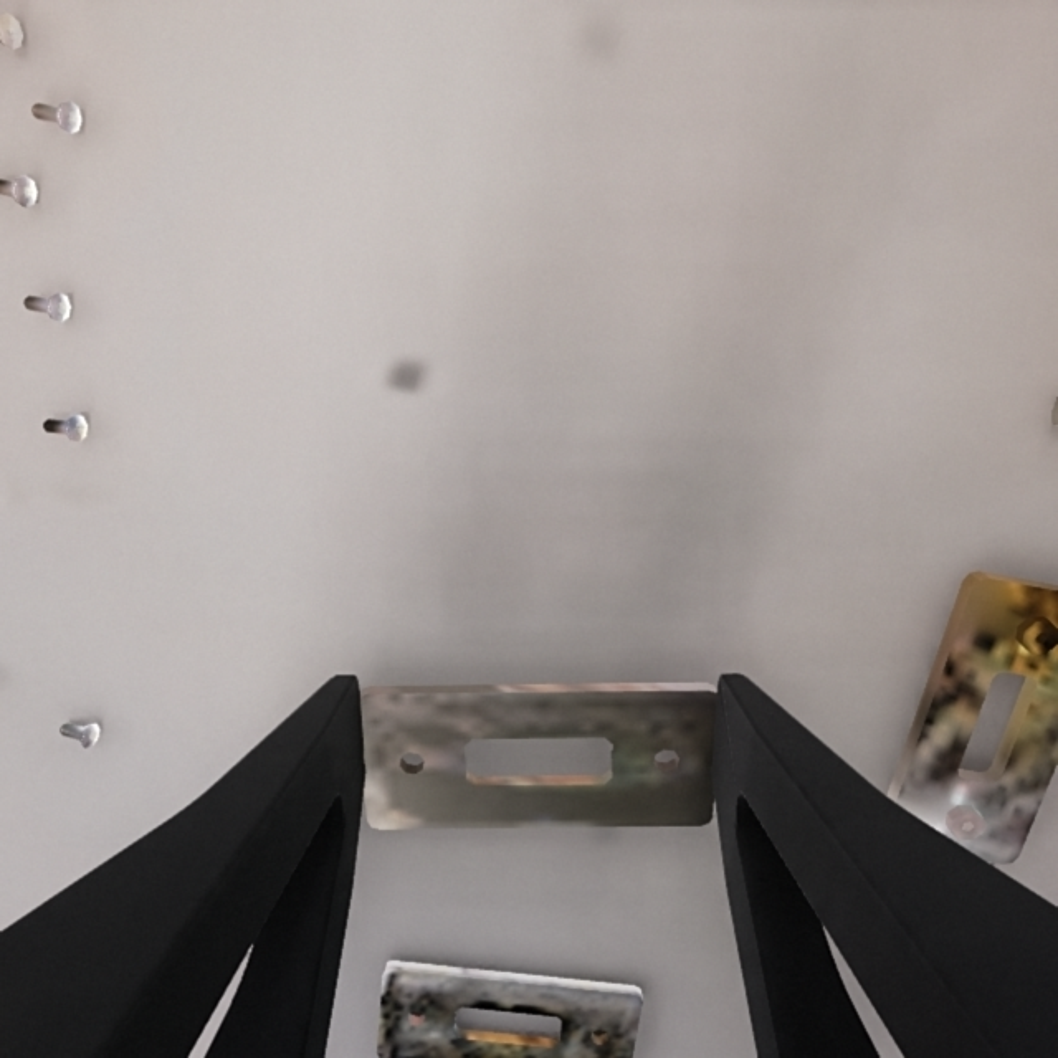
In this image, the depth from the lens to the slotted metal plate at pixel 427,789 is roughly 12 centimeters.
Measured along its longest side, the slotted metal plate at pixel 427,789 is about 5 centimeters.
